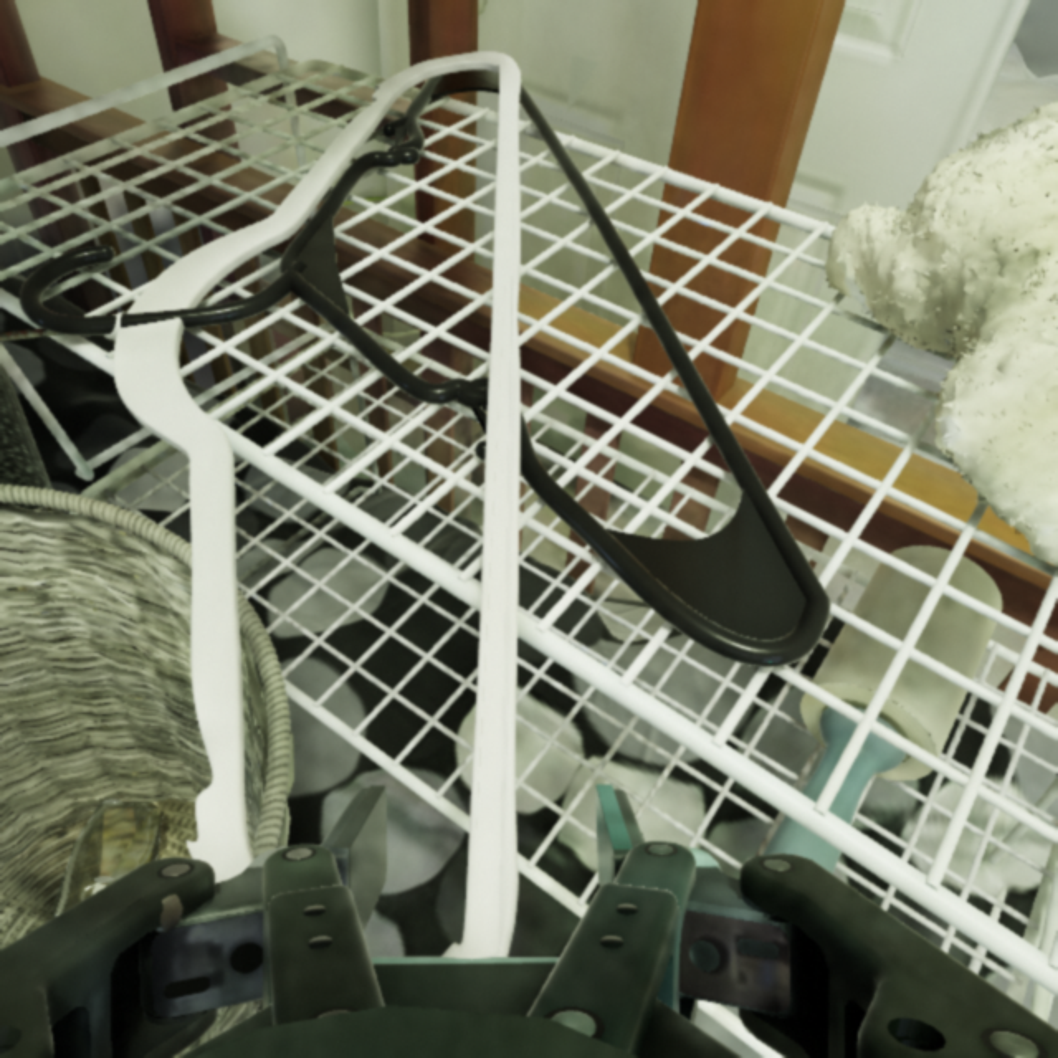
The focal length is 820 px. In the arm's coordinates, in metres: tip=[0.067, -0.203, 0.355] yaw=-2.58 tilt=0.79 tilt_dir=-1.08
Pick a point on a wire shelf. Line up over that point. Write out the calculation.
Wire shelf: pixel (769, 791)
Spot straight below the gripper: below the image
Gap right in the image ≈ 0.065 m
Gap up in the image ≈ 0.009 m
Image right, in the arm's axes = (cos(yaw), sin(yaw)) = (cos(-2.58), sin(-2.58)) = (-0.846, -0.533)
Image up, in the arm's axes = (-sin(yaw), cos(yaw)) = (0.533, -0.846)
Move = gap right × image right + gap up × image up = 0.065 × (-0.846, -0.533) + 0.009 × (0.533, -0.846) = (-0.050, -0.042) m
New position = tip + move = (0.067, -0.203) + (-0.050, -0.042) = (0.017, -0.245) m
Length of the move = √((-0.050)² + (-0.042)²) = 0.065 m
Lined up before moving (within 0.02 m)? 0.065 ≥ 0.02, so no
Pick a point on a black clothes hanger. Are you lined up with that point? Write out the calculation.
Black clothes hanger: pixel (703, 595)
Spot straight below the gripper: below the image
Gap right in the image ≈ 0.053 m
Gap up in the image ≈ 0.059 m
Image right, in the arm's axes = (cos(yaw), sin(yaw)) = (cos(-2.58), sin(-2.58)) = (-0.846, -0.533)
Image up, in the arm's axes = (-sin(yaw), cos(yaw)) = (0.533, -0.846)
Move = gap right × image right + gap up × image up = 0.053 × (-0.846, -0.533) + 0.059 × (0.533, -0.846) = (-0.013, -0.078) m
New position = tip + move = (0.067, -0.203) + (-0.013, -0.078) = (0.054, -0.281) m
Length of the move = √((-0.013)² + (-0.078)²) = 0.079 m
Lined up (within 0.02 m)? 0.079 ≥ 0.02, so no
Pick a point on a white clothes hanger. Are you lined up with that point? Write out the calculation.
White clothes hanger: pixel (200, 437)
Spot straight below the gripper: below the image
Gap right in the image ≈ -0.095 m
Gap up in the image ≈ 0.115 m
Image right, in the arm's axes = (cos(yaw), sin(yaw)) = (cos(-2.58), sin(-2.58)) = (-0.846, -0.533)
Image up, in the arm's axes = (-sin(yaw), cos(yaw)) = (0.533, -0.846)
Move = gap right × image right + gap up × image up = -0.095 × (-0.846, -0.533) + 0.115 × (0.533, -0.846) = (0.142, -0.047) m
New position = tip + move = (0.067, -0.203) + (0.142, -0.047) = (0.209, -0.250) m
Length of the move = √(0.142² + (-0.047)²) = 0.150 m
Lined up (within 0.02 m)? 0.150 ≥ 0.02, so no
